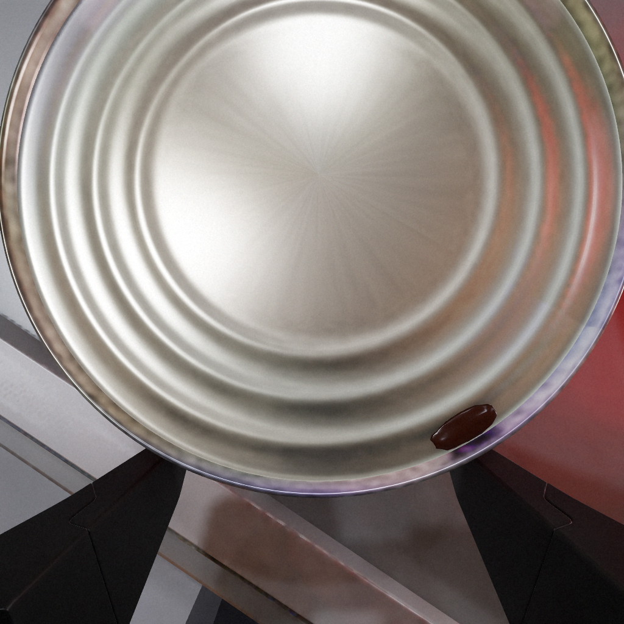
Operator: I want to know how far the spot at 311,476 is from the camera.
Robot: 11.1 centimeters
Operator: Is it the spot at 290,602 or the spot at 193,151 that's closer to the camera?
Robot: the spot at 193,151
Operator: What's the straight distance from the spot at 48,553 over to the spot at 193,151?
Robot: 9.1 centimeters
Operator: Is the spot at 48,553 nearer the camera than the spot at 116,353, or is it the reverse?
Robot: the spot at 48,553
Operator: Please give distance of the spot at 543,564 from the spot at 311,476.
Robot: 5.2 centimeters
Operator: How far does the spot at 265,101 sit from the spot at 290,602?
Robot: 19.4 centimeters
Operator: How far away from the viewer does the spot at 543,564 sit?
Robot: 9.4 centimeters
